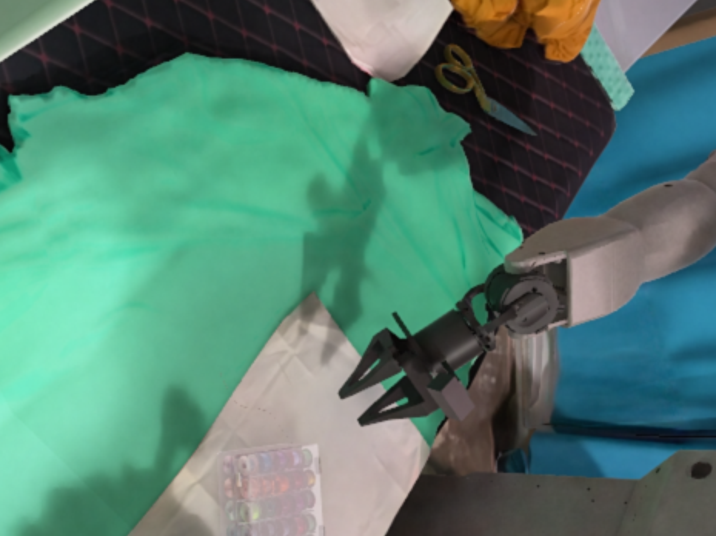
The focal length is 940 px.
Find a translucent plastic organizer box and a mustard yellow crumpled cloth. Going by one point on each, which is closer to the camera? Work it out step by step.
Translucent plastic organizer box: at (270, 515), depth: about 95.8 cm
Mustard yellow crumpled cloth: at (482, 10), depth: about 133.1 cm
Compare the depths: 95.8 < 133.1
Closer to the camera: translucent plastic organizer box
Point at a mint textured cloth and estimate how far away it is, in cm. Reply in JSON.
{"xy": [601, 65], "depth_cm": 159.7}
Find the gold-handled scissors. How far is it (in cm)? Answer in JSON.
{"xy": [495, 108], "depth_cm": 138.0}
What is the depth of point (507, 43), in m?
1.406
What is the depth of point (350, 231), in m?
1.160
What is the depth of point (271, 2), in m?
1.120
